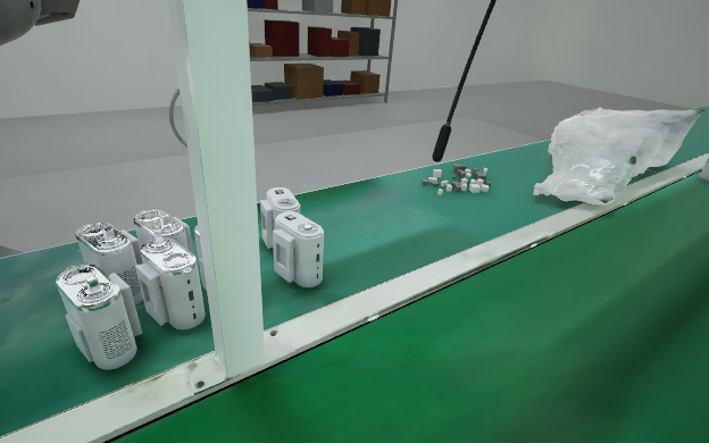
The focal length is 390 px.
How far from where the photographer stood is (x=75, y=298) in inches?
13.27

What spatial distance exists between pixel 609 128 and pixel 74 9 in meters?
1.041

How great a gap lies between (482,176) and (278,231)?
1.708 ft

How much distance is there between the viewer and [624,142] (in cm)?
81.6

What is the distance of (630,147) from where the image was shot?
0.804m

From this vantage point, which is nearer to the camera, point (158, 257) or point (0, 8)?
point (158, 257)

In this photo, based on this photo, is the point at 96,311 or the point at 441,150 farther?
the point at 441,150

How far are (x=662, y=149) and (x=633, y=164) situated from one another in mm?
263

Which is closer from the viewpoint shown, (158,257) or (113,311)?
(113,311)

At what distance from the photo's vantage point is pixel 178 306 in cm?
39.9

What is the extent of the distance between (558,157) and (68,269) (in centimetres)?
87.6

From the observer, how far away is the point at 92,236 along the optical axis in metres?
0.421

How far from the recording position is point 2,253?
3.000 feet

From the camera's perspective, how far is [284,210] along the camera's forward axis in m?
0.513

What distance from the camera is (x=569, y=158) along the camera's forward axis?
812 millimetres

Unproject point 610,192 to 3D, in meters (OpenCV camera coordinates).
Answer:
(0.477, -0.054, 0.727)

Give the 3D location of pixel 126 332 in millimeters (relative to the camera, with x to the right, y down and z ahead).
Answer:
(-215, 104, 364)
